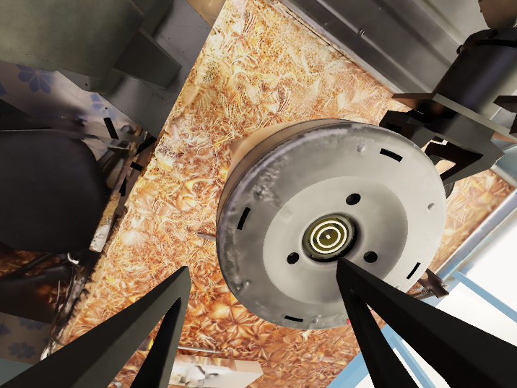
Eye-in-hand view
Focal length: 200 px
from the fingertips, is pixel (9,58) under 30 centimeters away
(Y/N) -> N
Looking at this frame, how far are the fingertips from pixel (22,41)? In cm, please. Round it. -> 40 centimeters
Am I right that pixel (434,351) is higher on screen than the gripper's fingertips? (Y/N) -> N
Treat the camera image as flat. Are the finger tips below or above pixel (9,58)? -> below
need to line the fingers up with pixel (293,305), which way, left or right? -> right
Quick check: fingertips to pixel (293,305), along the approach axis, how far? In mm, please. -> 15 millimeters
